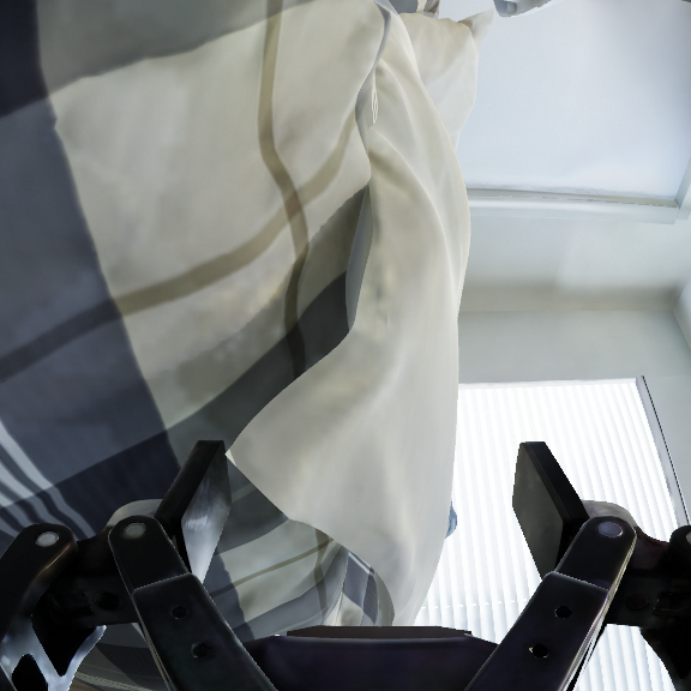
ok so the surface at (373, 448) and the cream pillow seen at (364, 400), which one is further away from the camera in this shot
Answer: surface at (373, 448)
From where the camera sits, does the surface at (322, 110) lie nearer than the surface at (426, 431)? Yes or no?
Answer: yes
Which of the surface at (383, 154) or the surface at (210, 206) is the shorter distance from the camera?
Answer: surface at (210, 206)
